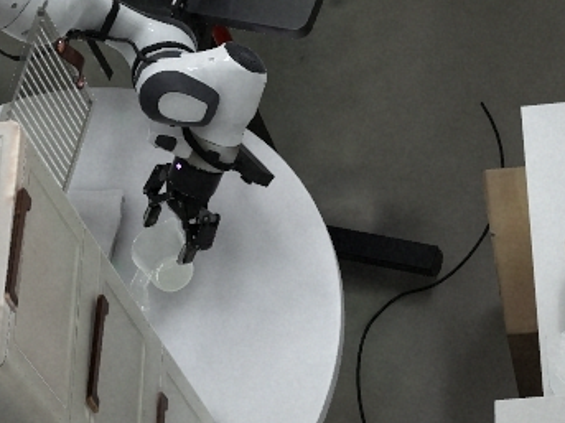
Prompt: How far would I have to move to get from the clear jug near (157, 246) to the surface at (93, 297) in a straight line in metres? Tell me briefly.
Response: Straight line: 0.63 m.

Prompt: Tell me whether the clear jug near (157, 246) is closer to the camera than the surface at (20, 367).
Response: nope

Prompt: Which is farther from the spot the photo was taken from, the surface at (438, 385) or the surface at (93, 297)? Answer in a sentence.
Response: My answer is the surface at (438, 385).

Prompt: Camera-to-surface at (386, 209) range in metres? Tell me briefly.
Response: Depth: 3.92 m.

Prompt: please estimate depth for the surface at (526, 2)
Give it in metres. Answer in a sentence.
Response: I'd estimate 4.09 m.

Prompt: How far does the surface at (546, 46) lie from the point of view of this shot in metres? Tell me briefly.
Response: Depth: 4.02 m.

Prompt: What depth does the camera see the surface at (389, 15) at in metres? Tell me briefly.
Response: Looks like 4.15 m.

